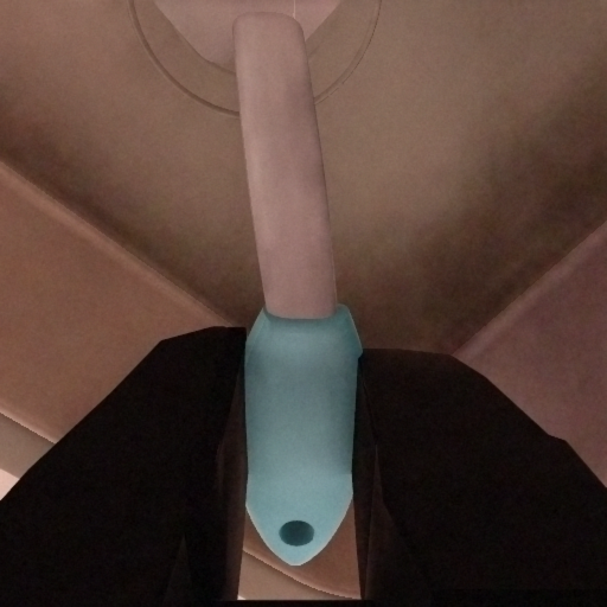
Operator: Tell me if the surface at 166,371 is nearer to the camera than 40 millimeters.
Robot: no
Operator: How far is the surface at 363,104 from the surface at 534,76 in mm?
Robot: 41 millimeters
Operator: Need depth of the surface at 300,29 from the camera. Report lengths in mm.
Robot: 60 millimeters
